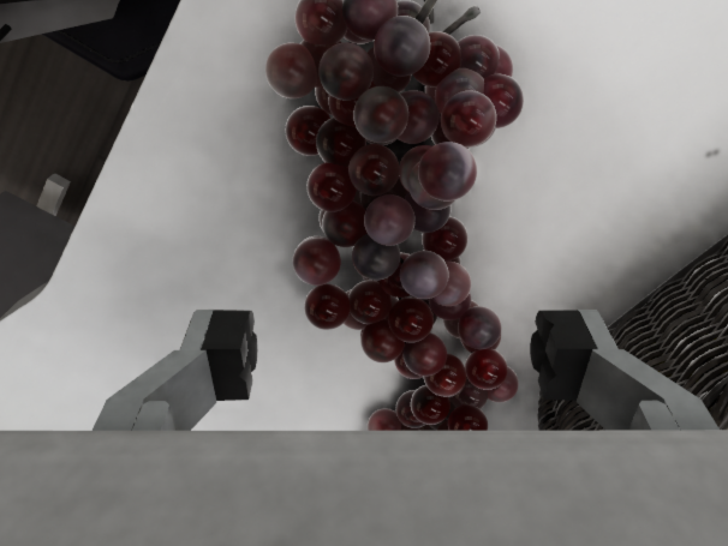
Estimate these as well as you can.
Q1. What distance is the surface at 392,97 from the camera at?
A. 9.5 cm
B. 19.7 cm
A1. B. 19.7 cm

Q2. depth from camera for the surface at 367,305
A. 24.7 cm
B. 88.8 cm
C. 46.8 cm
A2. A. 24.7 cm

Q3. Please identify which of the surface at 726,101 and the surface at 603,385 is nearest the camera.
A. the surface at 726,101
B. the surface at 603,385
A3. B. the surface at 603,385

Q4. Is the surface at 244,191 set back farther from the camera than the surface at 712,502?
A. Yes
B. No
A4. A. Yes

